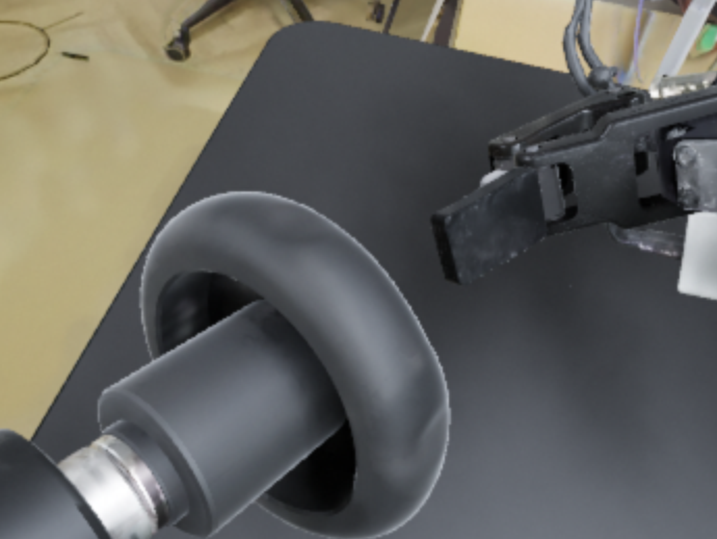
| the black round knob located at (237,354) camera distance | 0.108 meters |
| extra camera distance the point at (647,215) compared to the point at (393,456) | 0.100 meters |
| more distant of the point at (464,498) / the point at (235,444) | the point at (464,498) |
